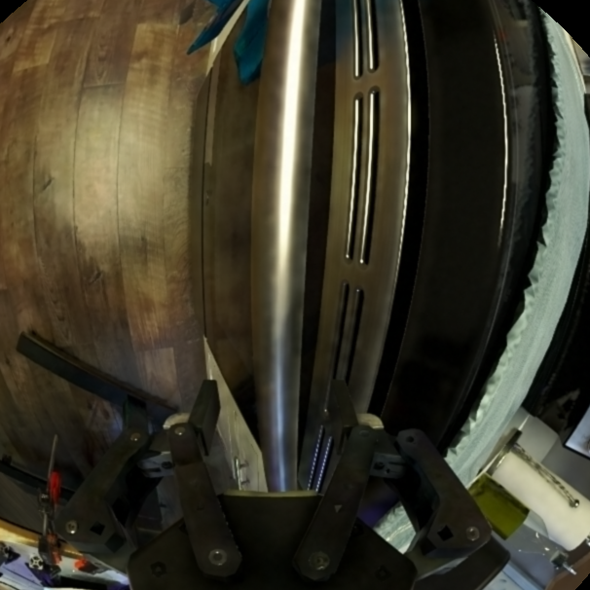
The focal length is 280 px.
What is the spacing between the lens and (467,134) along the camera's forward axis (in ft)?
0.285

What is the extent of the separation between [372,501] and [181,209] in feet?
2.994

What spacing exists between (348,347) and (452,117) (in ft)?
0.477

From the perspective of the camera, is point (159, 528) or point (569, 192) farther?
point (159, 528)

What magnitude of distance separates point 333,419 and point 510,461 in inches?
21.95

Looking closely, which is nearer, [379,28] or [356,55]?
[379,28]

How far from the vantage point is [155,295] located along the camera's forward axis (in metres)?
0.873

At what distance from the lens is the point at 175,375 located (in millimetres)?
990

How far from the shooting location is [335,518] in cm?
6.0

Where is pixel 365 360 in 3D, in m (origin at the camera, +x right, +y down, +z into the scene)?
(0.043, 0.039, 0.162)

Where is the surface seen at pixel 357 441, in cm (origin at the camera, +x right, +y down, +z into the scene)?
(2.5, 5.6, 9.5)

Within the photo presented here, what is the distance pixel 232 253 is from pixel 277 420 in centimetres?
31.2

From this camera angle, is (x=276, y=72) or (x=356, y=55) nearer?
(x=276, y=72)

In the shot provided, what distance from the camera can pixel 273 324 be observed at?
0.443 feet

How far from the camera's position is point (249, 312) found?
1.203ft

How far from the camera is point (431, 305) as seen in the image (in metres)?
0.117

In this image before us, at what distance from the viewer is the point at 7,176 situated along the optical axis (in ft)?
1.603
